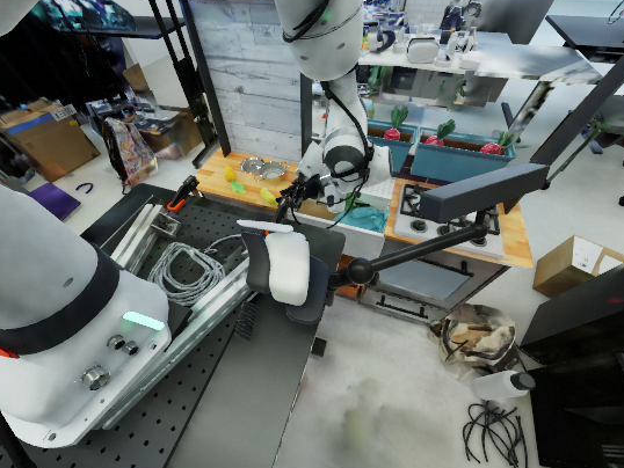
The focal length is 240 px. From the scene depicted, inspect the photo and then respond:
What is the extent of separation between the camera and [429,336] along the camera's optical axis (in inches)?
42.76

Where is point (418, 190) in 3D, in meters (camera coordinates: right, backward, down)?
(0.342, -0.802, -0.136)

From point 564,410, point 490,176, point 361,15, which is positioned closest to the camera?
point 490,176

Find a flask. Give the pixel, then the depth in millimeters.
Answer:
(516,384), 771 millimeters

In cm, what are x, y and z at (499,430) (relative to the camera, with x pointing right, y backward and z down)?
(68.9, -87.5, 73.3)

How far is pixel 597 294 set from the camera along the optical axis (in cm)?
86.0

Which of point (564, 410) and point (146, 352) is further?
point (564, 410)

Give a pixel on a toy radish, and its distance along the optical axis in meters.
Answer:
[396, 117], 0.763 meters

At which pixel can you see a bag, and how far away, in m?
[481, 333], 0.974 m

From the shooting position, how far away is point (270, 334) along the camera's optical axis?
41.6 centimetres

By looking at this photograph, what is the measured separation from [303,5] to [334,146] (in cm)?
24.9

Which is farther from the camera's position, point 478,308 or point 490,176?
point 478,308

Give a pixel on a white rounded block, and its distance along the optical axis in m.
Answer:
(287,255), 0.334 m

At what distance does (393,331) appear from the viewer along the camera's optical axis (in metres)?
1.098

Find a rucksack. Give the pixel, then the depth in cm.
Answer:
[131,162], 165.9 cm

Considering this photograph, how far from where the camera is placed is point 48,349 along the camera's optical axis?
0.241 m

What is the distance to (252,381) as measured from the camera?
1.211 feet

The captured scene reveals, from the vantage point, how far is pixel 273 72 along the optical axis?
2.407 ft

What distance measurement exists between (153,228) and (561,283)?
5.325 ft

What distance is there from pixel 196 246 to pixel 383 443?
0.956m

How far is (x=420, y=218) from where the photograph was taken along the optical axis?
2.468 ft

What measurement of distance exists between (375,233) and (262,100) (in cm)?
56.8
